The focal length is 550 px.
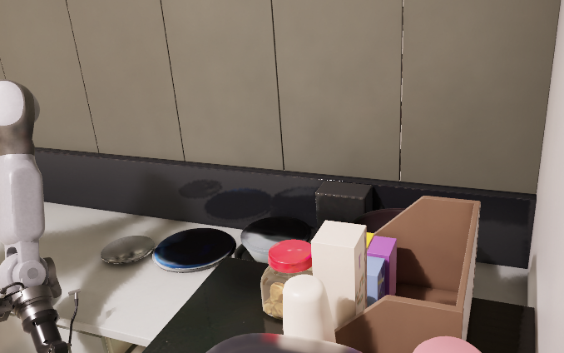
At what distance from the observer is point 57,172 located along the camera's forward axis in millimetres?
1720

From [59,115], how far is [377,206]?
38.84 inches

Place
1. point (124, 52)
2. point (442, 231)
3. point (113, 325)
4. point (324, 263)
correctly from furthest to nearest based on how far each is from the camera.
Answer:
point (124, 52)
point (113, 325)
point (442, 231)
point (324, 263)

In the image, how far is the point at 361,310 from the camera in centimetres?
78.0

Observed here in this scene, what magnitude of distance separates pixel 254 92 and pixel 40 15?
2.187ft

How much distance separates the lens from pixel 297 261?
93.2cm

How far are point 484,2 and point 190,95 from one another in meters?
0.747

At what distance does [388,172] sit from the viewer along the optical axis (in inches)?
52.21

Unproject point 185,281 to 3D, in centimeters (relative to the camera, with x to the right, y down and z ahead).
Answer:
(-23.1, 25.1, 131.7)

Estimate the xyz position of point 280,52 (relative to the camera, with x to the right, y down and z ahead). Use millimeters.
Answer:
(-3, -294, 1308)

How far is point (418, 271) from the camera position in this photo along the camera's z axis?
40.27 inches

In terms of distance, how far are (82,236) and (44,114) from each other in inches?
15.98

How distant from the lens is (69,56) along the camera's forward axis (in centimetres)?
155.3

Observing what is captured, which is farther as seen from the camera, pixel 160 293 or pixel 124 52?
pixel 124 52

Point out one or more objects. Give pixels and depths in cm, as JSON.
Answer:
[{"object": "shallow round dish", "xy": [128, 250], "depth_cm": 145.5}, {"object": "purple carton", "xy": [379, 246], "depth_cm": 95.6}, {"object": "glossy dark disc", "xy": [168, 254], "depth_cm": 143.0}]

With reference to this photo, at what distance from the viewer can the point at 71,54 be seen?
5.079ft

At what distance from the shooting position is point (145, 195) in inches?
63.68
